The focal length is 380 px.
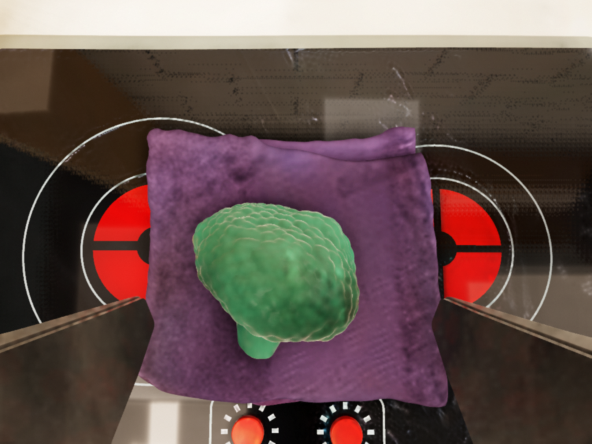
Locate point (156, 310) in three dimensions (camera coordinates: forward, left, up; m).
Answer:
(0.133, 0.048, -0.030)

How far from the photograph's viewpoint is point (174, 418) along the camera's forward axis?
14.7 cm

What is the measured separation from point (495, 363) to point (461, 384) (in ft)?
0.058

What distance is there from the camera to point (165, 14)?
17.2 cm

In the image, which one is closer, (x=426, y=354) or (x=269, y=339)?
(x=269, y=339)

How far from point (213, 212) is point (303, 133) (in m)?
0.053

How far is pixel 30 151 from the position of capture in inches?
6.31

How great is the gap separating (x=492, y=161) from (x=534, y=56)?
0.051 meters

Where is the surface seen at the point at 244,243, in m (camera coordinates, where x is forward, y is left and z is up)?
(0.098, 0.013, -0.006)

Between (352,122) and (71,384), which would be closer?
(71,384)

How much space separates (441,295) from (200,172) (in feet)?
0.344

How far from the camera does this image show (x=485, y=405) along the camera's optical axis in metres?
0.076

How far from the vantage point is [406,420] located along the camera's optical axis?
0.482 ft

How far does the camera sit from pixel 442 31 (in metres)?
0.171

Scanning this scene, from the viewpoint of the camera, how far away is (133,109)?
16.2 centimetres

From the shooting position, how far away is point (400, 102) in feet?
0.532

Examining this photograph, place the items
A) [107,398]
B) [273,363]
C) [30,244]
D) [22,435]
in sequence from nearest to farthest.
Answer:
1. [22,435]
2. [107,398]
3. [273,363]
4. [30,244]
